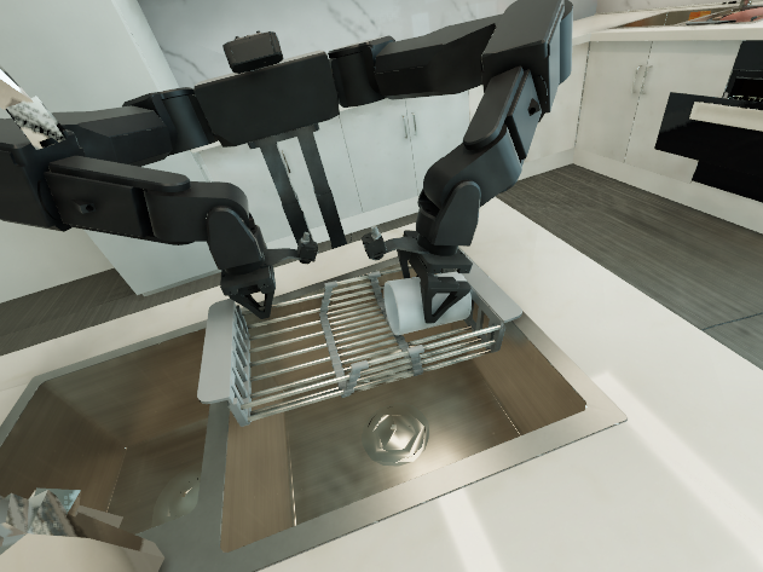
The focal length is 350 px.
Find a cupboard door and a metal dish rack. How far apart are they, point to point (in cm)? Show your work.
Cupboard door: pixel (375, 163), depth ≈ 223.1 cm
Metal dish rack: pixel (215, 369), depth ≈ 42.4 cm
Difference in the image plane ≈ 95.8 cm
Depth difference = 223.1 − 42.4 = 180.7 cm
Distance = √(difference in the image plane² + depth difference²) = √(95.8² + 180.7²) = 204.5 cm
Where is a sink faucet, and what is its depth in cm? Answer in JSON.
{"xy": [4, 530], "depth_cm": 22.4}
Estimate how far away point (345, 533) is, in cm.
31.3
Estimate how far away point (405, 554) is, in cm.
29.4
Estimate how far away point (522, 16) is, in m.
0.484
